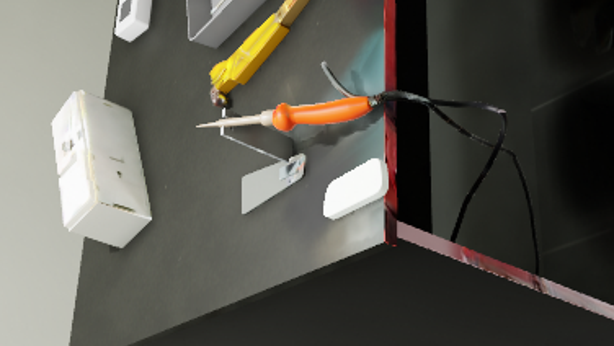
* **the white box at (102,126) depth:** 1.41 m
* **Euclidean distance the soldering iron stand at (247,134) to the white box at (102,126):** 0.39 m
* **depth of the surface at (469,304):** 1.22 m
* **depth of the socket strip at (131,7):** 1.53 m
